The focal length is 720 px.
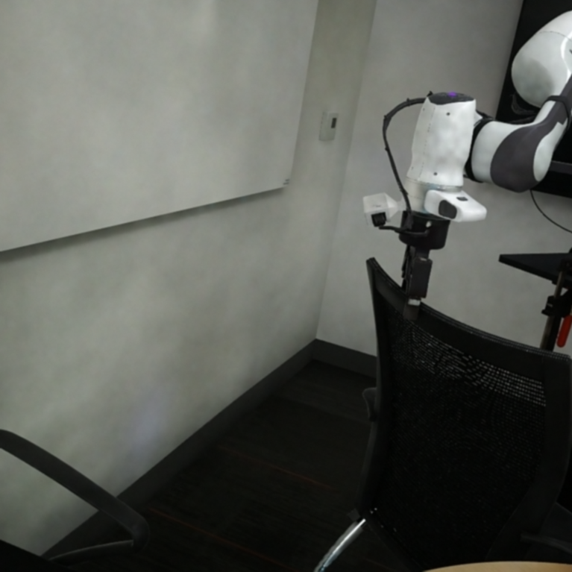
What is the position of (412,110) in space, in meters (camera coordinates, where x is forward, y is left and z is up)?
(2.899, -0.509, 0.706)

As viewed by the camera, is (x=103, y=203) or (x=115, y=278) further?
(x=115, y=278)

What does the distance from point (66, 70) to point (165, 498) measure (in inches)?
51.50

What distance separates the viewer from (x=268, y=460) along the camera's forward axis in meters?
2.411

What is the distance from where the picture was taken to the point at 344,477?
2381 millimetres

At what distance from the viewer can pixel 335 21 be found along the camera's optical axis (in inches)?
98.61

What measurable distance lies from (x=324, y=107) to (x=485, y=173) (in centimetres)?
159.2

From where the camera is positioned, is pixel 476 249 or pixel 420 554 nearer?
pixel 420 554

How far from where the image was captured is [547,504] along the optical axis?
1073mm

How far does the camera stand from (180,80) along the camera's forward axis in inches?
64.45

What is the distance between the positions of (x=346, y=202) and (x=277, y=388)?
2.762ft

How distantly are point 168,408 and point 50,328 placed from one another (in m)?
0.671

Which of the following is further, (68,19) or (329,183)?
(329,183)

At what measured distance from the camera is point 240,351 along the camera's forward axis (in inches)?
97.56

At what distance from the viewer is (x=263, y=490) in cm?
223.9

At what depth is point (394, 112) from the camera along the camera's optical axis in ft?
3.782

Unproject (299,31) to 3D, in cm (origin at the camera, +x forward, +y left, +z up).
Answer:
(217.2, -4.0, 76.4)
